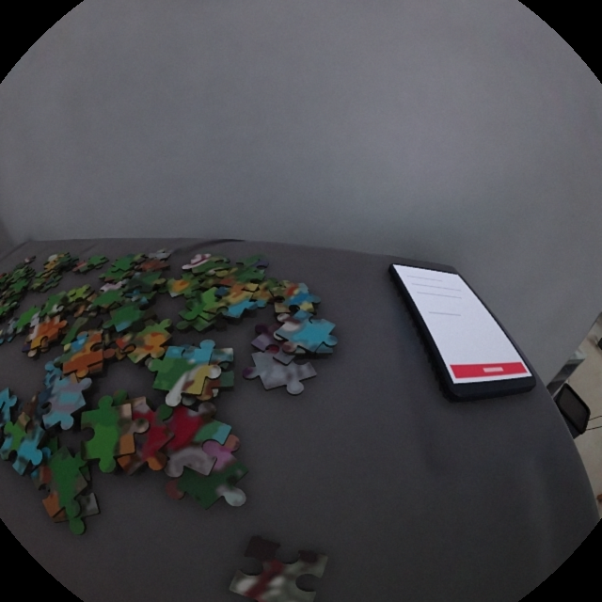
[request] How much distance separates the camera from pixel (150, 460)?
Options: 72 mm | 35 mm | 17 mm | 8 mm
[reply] 72 mm
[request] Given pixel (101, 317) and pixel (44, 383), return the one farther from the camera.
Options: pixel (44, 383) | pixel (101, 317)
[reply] pixel (101, 317)
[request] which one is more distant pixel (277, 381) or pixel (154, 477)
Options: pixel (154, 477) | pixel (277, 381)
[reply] pixel (277, 381)
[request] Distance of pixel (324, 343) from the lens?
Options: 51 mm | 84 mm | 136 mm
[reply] 136 mm
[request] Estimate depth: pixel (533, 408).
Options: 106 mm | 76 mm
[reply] 106 mm
